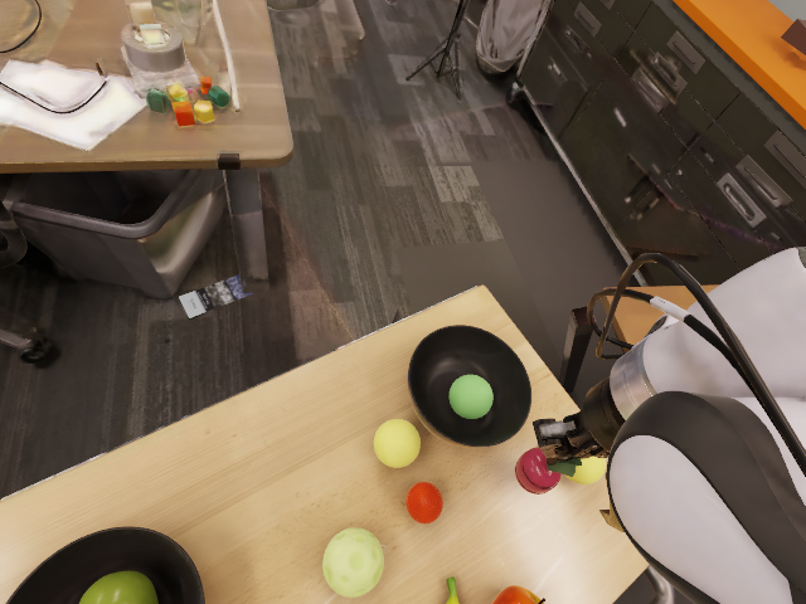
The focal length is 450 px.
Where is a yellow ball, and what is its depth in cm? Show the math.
Position in the image: (393, 441)
Opposite edges: (397, 419), (397, 467)
Span in the image = 467 - 419 = 48 px
True span ~ 5.7 cm
Distance from the camera = focal length * true span / span in the image = 450 * 5.7 / 48 = 53.4 cm
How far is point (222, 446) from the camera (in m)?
0.546
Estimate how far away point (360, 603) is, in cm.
49.2
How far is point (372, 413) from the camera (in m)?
0.607
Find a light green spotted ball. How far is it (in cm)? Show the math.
Position in the image: (350, 568)
Opposite edges: (326, 549), (380, 576)
Span in the image = sqrt((380 - 326)**2 + (576 - 549)**2) = 60 px
True span ~ 6.4 cm
Distance from the camera = focal length * true span / span in the image = 450 * 6.4 / 60 = 48.0 cm
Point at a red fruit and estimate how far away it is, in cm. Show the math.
Position in the image: (427, 501)
Opposite edges: (405, 503), (442, 503)
Span in the image = 442 - 405 = 37 px
True span ~ 4.4 cm
Distance from the camera = focal length * true span / span in the image = 450 * 4.4 / 37 = 53.5 cm
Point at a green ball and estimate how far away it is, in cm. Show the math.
Position in the image: (472, 398)
Opposite edges: (471, 374), (471, 419)
Span in the image = 419 - 374 = 45 px
True span ~ 5.8 cm
Distance from the camera = focal length * true span / span in the image = 450 * 5.8 / 45 = 58.0 cm
